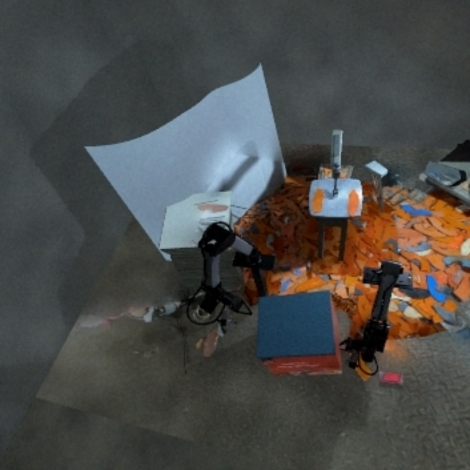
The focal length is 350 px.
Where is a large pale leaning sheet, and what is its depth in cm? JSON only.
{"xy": [232, 152], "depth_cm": 205.0}
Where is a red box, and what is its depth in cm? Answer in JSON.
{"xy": [297, 333], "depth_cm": 156.2}
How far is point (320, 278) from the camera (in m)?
2.039
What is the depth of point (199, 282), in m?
2.136
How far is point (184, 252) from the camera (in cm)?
188.6
